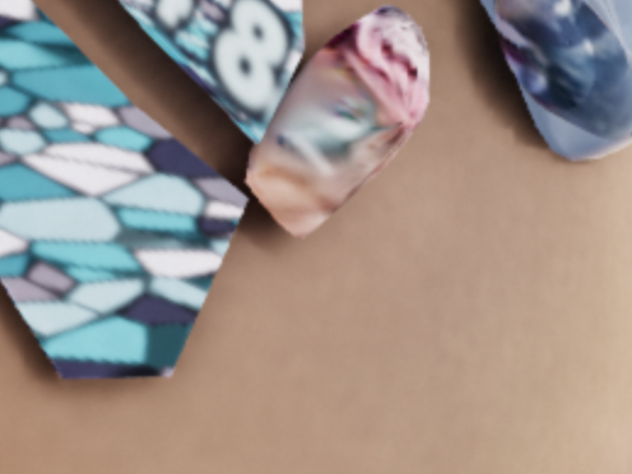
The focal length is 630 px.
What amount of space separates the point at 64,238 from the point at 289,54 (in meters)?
0.11

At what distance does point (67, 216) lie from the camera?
0.602ft

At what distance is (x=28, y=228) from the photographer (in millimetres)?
176

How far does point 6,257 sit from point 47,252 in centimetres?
1.3

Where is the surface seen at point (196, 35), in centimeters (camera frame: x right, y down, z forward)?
(-3.9, -7.0, 20.9)

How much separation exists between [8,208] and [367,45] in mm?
152

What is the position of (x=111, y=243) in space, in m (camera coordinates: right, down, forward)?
(-0.063, 0.001, 0.190)

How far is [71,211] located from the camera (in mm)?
184

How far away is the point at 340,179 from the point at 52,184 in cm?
9.5

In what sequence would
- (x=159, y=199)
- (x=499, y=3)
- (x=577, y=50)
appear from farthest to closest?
(x=499, y=3)
(x=577, y=50)
(x=159, y=199)

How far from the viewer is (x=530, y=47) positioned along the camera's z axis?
0.947ft

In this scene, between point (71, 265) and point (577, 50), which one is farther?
point (577, 50)

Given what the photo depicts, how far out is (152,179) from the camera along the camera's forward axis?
20.0 centimetres

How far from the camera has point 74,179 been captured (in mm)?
186

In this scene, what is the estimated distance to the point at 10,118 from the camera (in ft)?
0.58

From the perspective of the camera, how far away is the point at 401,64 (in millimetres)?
247

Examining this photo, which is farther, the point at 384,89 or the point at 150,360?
the point at 384,89
